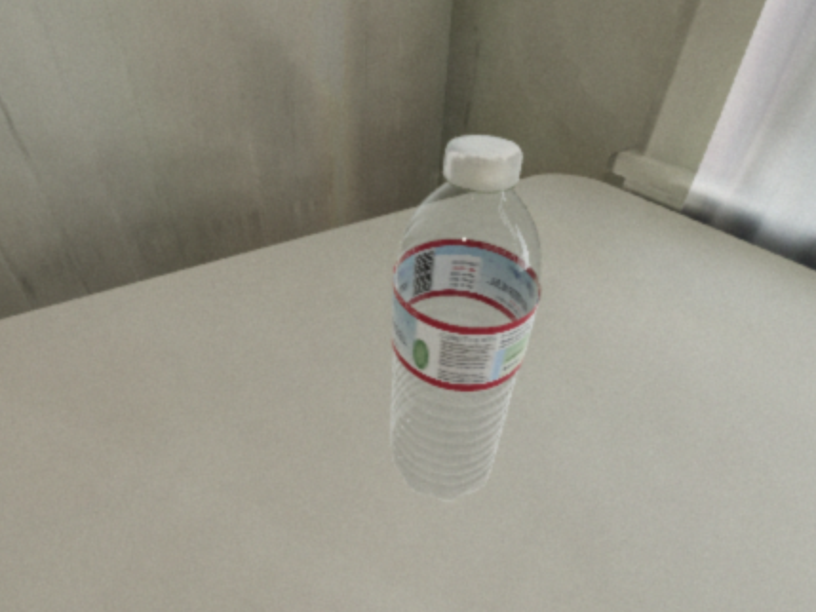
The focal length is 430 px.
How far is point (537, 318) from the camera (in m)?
0.371
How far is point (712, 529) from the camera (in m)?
0.231
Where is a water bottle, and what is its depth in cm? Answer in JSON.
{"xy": [495, 246], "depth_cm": 15.2}
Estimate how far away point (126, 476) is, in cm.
24.5
